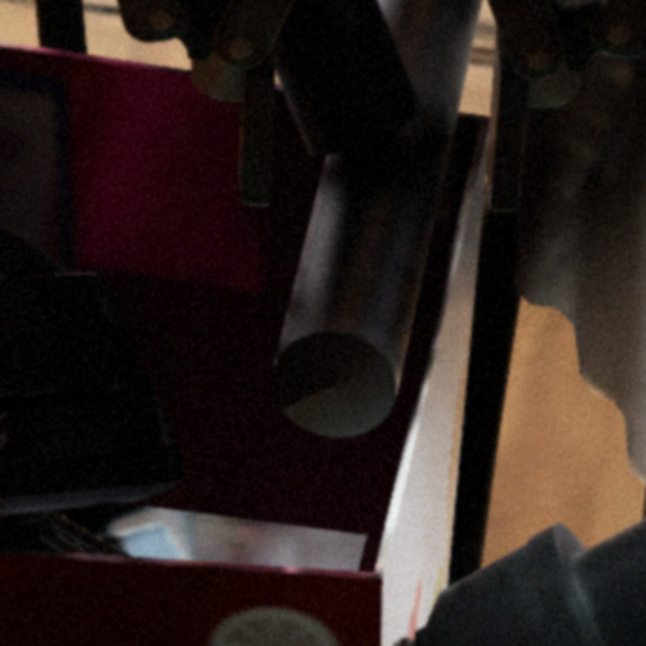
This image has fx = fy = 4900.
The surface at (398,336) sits 122 centimetres from the camera.
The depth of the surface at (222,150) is 138 centimetres.
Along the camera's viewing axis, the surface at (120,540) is 134 centimetres out.
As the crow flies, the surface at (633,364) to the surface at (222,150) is 16 centimetres.
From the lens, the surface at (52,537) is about 129 centimetres away.
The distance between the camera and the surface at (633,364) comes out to 147 centimetres.
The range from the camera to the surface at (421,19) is 134 centimetres.
